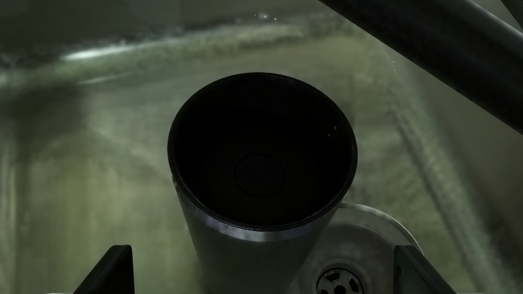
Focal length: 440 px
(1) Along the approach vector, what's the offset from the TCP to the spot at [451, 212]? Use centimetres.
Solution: 18.8 centimetres.
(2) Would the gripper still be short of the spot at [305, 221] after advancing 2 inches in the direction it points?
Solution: No.
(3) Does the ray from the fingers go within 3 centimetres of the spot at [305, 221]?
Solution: Yes.
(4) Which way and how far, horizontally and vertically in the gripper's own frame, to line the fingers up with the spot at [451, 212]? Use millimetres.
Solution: Right by 151 millimetres, then down by 47 millimetres.
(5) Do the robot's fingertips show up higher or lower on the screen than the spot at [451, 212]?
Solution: Lower.
